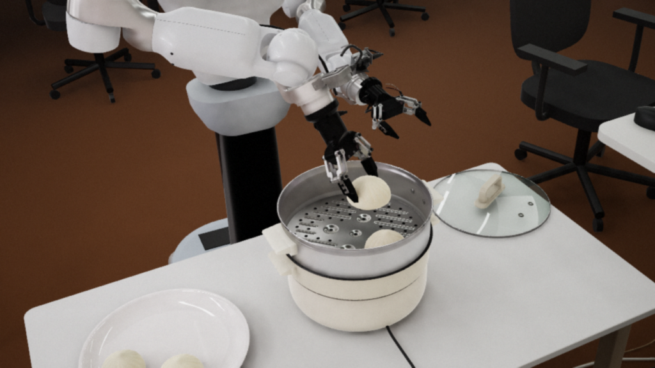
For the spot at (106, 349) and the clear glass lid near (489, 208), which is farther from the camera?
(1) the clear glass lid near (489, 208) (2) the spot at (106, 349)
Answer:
1
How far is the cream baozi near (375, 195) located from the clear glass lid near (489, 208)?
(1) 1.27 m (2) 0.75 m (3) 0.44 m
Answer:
3
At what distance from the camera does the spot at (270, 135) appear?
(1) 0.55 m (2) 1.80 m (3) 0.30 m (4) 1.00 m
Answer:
2
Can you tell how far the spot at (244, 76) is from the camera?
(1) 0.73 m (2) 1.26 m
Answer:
2
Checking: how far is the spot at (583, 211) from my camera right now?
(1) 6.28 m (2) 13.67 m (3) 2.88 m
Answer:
3
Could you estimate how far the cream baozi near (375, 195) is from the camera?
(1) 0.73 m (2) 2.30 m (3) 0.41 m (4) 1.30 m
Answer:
4
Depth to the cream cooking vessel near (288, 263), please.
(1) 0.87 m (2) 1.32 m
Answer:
2
